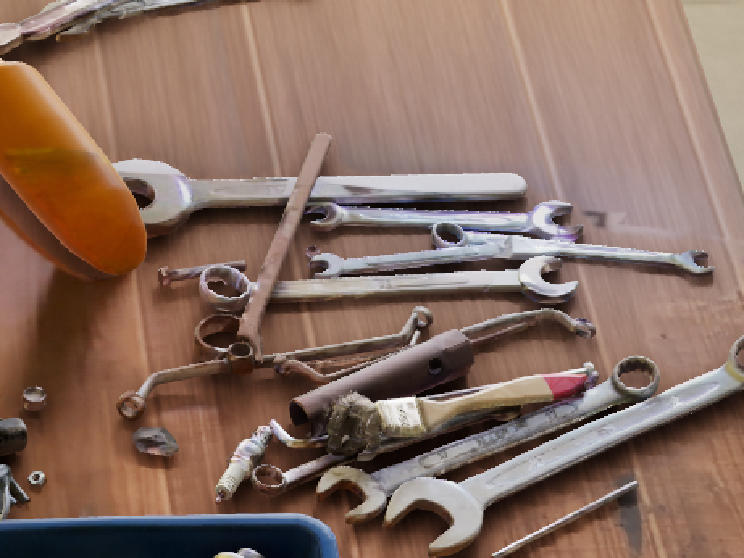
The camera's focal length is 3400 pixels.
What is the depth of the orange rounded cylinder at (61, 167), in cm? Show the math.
Actual size ≈ 4.7 cm
Endpoints: (22, 200), (94, 142)
Apparent size = sqrt((94 - 22)^2 + (200 - 142)^2) = 92 px
Distance = focal length * actual size / apparent size = 3400 * 4.7 / 92 = 173.7 cm
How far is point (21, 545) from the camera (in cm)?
154.2
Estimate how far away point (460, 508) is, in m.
1.621
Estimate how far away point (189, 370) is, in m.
1.667
